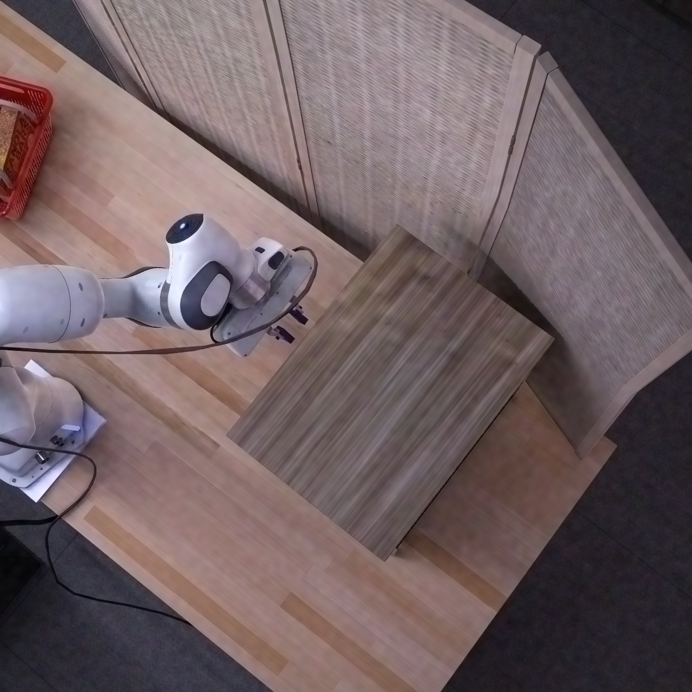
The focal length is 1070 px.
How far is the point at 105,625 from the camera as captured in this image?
278.8cm

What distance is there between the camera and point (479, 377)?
1.609 m

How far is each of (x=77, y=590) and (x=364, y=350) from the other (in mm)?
1532

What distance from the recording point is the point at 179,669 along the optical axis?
2.755 m

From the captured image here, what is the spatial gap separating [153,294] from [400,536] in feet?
1.766

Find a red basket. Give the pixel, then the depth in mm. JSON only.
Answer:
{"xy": [11, 209], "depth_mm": 2109}

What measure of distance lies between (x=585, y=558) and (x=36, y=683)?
4.793 ft

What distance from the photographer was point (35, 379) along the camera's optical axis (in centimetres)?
189.1

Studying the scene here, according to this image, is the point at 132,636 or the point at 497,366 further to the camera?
the point at 132,636

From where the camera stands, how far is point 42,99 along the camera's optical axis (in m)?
2.145

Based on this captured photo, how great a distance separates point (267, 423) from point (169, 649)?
1.376 metres

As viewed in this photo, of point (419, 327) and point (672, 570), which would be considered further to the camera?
point (672, 570)

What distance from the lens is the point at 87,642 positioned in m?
2.780

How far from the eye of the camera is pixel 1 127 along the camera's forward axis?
211.4cm

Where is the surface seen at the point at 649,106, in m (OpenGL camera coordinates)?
(0.859, 0.679, -3.017)

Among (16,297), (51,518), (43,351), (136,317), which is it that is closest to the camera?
(16,297)

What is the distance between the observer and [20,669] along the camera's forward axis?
2.775 meters

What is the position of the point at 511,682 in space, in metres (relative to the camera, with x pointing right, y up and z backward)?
(0.420, -0.855, -2.708)
